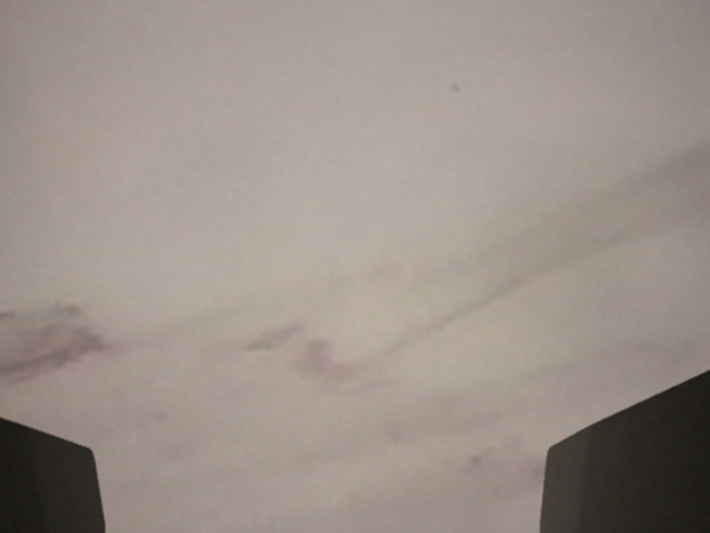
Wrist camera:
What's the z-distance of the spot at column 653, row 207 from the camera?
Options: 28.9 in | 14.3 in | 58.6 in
14.3 in

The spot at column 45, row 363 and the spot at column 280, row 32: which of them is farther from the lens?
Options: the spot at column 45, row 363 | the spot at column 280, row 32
the spot at column 280, row 32

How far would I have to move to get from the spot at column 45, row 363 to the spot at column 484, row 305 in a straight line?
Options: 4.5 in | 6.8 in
6.8 in

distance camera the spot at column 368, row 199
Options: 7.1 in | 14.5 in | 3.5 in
14.5 in

